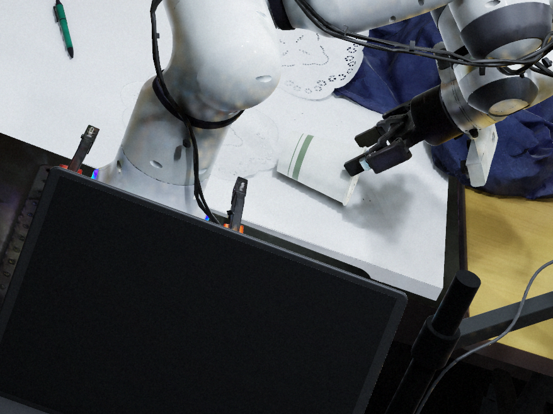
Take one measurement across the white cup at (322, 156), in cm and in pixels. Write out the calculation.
True size ≈ 7.3 cm
Opposite edges: (312, 188), (328, 139)
Size in pixels = √((328 − 312)² + (188 − 139)²) = 52 px
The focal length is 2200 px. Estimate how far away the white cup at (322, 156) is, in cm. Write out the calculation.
Distance = focal length × true size ÷ size in pixels = 2200 × 7.3 ÷ 52 = 308.8 cm
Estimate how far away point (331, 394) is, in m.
2.16
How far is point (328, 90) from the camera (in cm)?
335.4
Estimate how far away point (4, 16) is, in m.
3.23
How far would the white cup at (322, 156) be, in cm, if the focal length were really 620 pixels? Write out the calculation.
Distance = focal length × true size ÷ size in pixels = 620 × 7.3 ÷ 52 = 87.0 cm
